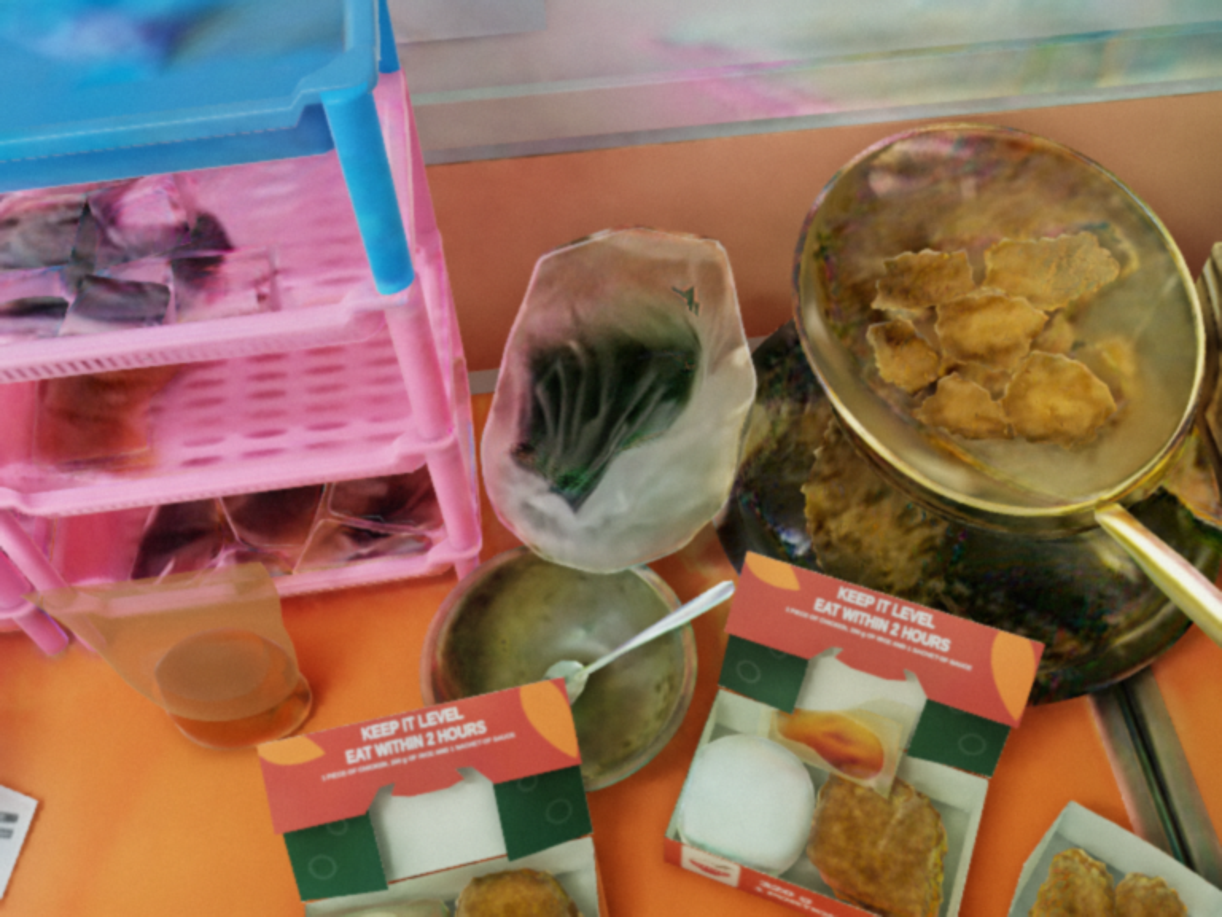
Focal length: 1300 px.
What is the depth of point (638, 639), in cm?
85.0
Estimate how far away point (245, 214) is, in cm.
77.1
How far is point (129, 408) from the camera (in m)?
0.854
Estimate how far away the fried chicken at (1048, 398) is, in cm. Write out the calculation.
Physical size ≈ 7.1 cm
Endpoints: (1013, 374), (1097, 433)
Size in the image = √((1097 - 1013)² + (433 - 374)²) = 103 px
Distance = focal length · physical size / size in the image = 1300 · 7.1 / 103 = 89.6 cm
